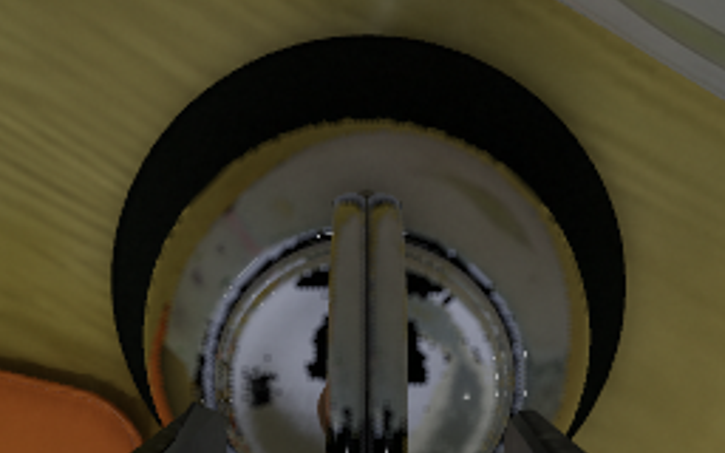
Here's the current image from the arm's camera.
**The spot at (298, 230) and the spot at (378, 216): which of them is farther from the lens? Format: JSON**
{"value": "spot at (298, 230)"}

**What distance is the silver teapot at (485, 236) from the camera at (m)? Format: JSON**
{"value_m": 0.21}

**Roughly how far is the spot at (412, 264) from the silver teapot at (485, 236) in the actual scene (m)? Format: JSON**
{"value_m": 0.02}

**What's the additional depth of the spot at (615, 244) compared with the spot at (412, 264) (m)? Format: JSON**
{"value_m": 0.09}

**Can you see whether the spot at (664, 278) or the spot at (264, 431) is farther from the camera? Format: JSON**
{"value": "spot at (664, 278)"}

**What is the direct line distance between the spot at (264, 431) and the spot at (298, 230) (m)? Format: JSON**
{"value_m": 0.05}

